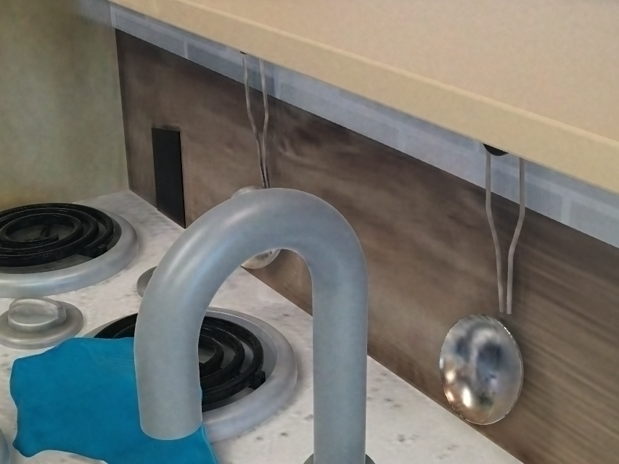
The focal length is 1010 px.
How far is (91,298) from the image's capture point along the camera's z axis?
0.661 metres

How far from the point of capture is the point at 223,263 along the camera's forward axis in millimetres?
297

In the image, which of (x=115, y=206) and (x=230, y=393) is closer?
(x=230, y=393)

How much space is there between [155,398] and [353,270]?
3.05 inches

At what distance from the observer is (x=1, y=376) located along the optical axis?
1.888 ft

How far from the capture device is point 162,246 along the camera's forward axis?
73.4 centimetres

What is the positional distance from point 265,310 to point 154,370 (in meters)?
0.346

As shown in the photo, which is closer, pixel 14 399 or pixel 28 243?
pixel 14 399

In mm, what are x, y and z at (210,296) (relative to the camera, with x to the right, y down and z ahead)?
(-29, 19, 298)

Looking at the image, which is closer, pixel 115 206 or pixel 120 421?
pixel 120 421

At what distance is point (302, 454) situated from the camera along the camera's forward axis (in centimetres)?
50.6

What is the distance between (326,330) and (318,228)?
0.043 m

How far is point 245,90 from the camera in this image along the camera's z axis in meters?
0.612

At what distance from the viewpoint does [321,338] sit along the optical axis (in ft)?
1.136

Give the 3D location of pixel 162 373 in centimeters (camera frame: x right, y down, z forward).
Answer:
(-4.3, 4.2, 29.8)

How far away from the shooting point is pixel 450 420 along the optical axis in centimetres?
53.1

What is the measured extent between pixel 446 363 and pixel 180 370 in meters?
0.227
